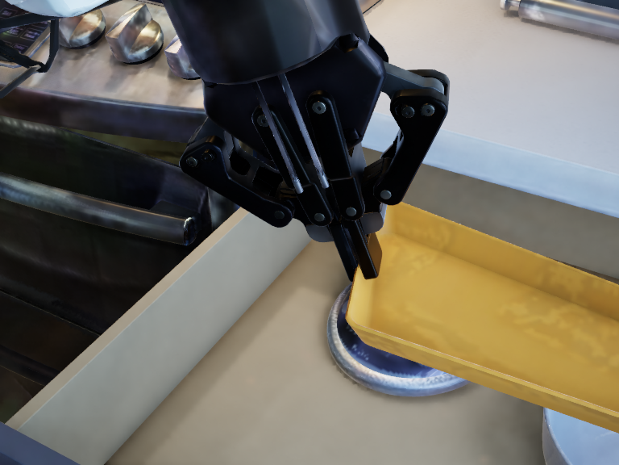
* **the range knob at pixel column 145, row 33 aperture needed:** 0.05 m
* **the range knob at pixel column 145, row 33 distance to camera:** 0.78 m
